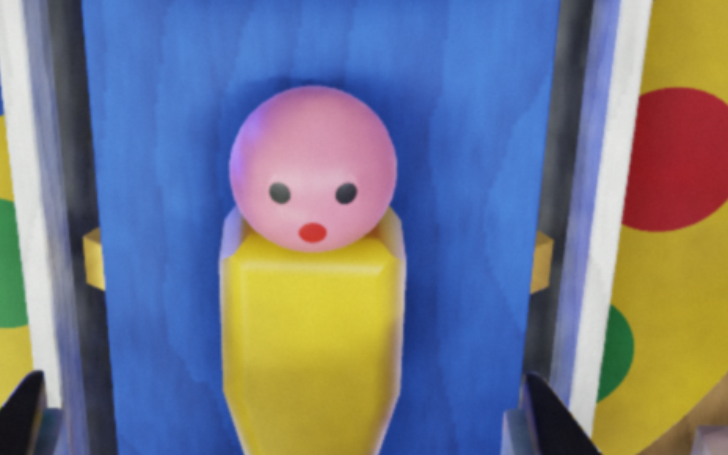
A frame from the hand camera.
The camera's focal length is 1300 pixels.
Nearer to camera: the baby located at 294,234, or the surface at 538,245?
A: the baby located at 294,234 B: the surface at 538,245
A
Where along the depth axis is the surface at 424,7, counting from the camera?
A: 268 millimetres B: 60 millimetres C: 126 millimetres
C
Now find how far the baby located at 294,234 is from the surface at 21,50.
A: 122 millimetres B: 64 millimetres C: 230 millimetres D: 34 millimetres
D
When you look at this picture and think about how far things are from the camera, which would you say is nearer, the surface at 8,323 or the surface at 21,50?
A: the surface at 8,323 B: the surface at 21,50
B
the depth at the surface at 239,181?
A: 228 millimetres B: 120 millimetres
B
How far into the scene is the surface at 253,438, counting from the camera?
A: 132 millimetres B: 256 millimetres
A
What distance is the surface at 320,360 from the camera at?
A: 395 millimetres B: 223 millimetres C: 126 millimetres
C
